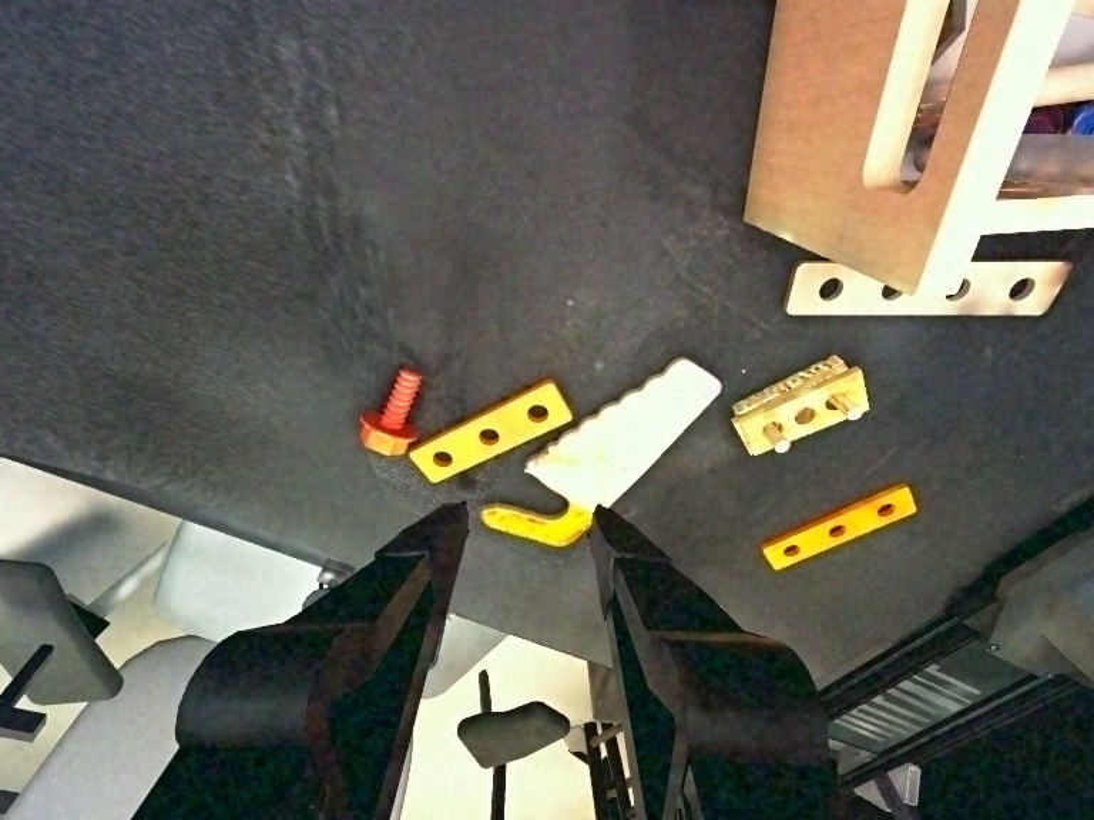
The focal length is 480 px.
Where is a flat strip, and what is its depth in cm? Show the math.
Location: (476, 447)
Endpoints: (420, 469), (563, 397)
Apparent size = sqrt((563 - 420)^2 + (469 - 397)^2) = 160 px
Real size ≈ 10.8 cm
Distance = focal length * real size / apparent size = 480 * 10.8 / 160 = 32.4 cm
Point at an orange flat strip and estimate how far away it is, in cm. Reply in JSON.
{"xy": [900, 503], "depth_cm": 34.6}
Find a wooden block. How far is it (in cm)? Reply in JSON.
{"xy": [845, 382], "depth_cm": 27.4}
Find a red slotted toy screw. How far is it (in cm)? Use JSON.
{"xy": [392, 439], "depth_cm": 27.1}
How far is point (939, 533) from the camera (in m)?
0.371
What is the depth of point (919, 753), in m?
0.532
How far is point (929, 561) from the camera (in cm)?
38.8
